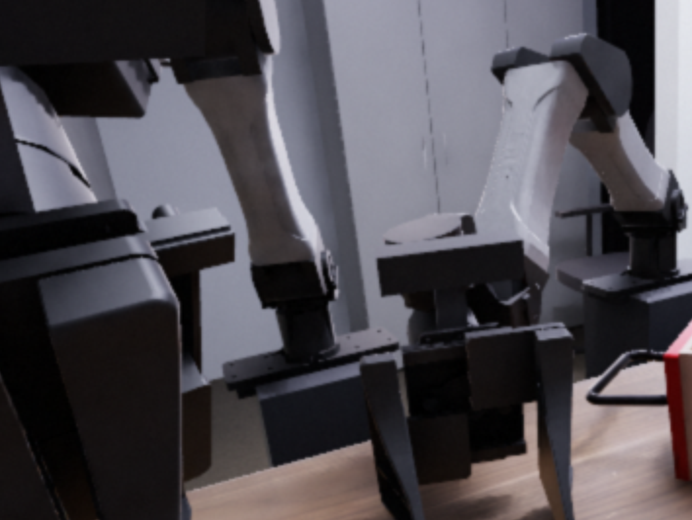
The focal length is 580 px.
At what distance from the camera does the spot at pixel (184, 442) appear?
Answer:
16.8 centimetres
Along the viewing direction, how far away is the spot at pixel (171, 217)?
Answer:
13.2 centimetres
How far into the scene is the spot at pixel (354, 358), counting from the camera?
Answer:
66.1 centimetres
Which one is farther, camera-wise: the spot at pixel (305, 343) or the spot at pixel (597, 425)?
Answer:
the spot at pixel (305, 343)
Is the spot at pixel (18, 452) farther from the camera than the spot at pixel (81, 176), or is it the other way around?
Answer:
the spot at pixel (81, 176)
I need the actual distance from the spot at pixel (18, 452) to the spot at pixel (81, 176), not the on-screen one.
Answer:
10.2 centimetres
